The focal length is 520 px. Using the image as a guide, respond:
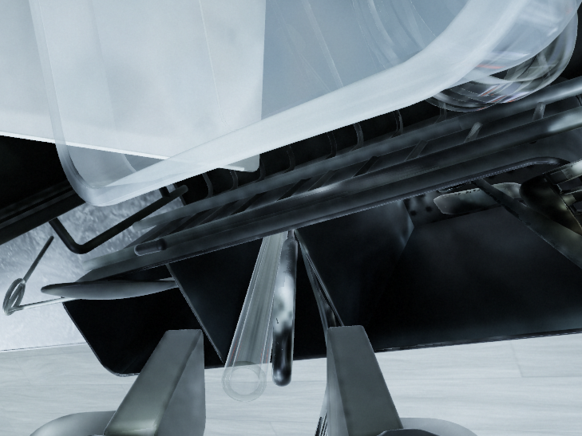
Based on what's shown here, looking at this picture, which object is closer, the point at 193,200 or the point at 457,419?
the point at 193,200

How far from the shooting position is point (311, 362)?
5.527 ft

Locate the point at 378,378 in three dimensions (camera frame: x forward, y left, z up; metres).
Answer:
(0.078, -0.013, -0.024)

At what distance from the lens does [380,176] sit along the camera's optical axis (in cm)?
17.9

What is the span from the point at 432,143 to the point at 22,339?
2.112 feet

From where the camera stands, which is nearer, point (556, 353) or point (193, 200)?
point (193, 200)

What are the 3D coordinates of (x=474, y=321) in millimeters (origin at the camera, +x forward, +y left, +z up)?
(188, -67, -38)

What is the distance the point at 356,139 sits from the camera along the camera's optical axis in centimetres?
31.9

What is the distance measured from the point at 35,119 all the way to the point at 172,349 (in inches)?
5.81

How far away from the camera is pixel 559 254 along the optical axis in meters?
0.202

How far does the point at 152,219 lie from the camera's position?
30.8 centimetres

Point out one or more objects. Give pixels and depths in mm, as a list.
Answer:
- dark utensil [78, 289]: 229 mm
- metal utensil [283, 322]: 95 mm

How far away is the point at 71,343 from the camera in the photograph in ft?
2.031

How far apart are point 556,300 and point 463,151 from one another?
2.51 inches

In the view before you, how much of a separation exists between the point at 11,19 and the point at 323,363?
1.577m

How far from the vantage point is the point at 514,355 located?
1.335 meters

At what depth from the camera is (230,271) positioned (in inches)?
10.43

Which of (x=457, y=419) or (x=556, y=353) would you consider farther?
(x=457, y=419)
